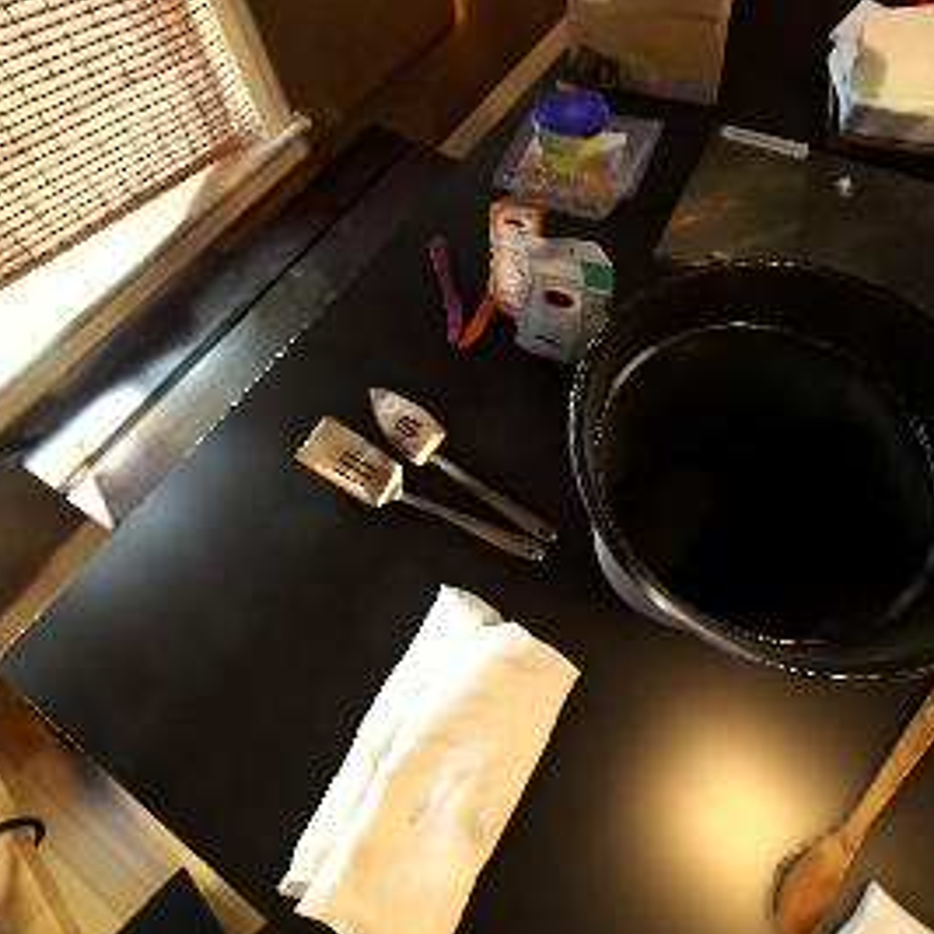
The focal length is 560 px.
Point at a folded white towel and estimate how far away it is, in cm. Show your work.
Pixel: (365, 851)
Endpoints: (353, 746), (506, 822)
Size in pixels = √((506 − 353)² + (822 − 746)²) = 171 px
Physical size ≈ 14.2 cm
Depth = focal length × physical size / size in pixels = 560 × 14.2 / 171 = 46.5 cm
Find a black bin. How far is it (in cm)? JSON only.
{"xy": [865, 519], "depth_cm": 44.0}
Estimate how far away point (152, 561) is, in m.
0.586
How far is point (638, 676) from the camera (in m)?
0.528
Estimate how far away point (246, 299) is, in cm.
112.3
